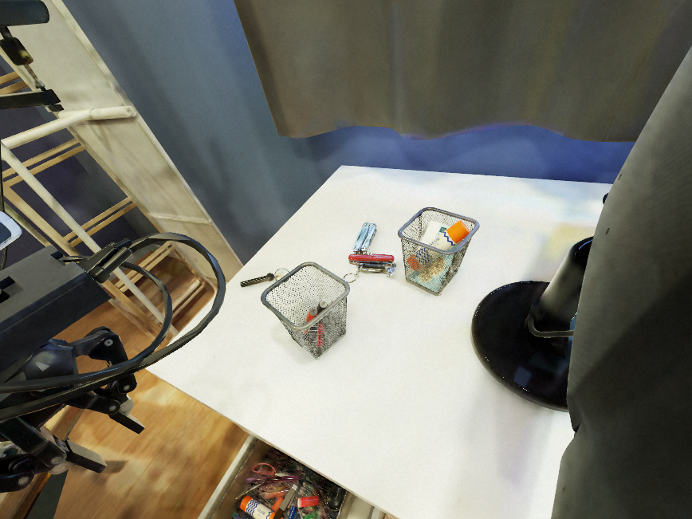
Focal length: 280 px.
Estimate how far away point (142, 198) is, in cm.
120.7
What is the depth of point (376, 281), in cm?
53.2
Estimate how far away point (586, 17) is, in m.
0.446
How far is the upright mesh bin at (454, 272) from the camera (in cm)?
46.0
